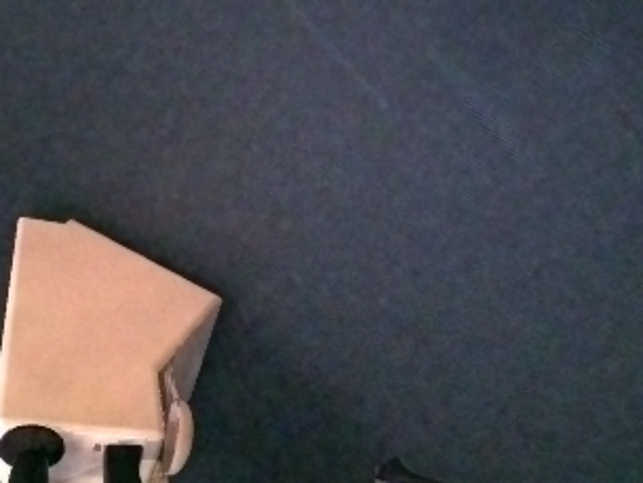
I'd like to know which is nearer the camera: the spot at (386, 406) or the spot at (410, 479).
Closer: the spot at (410, 479)

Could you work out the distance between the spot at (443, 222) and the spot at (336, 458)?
~0.142m

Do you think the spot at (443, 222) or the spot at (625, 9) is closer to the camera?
The spot at (625, 9) is closer to the camera.

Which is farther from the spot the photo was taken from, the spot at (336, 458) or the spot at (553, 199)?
Probably the spot at (336, 458).

